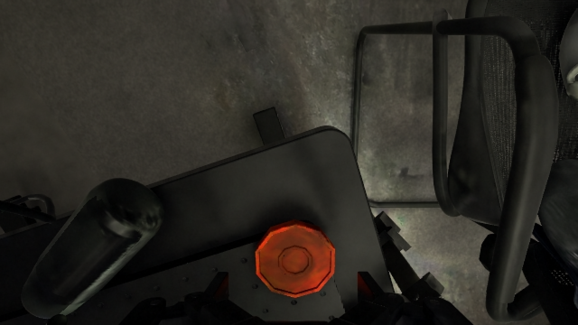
* **measured fingertip distance to the dark grey office chair at (x=522, y=189):** 272 millimetres
* **fingertip distance (the orange disc at (x=311, y=264)):** 24 millimetres
* **left or right from the fingertips to pixel (x=187, y=259):** left
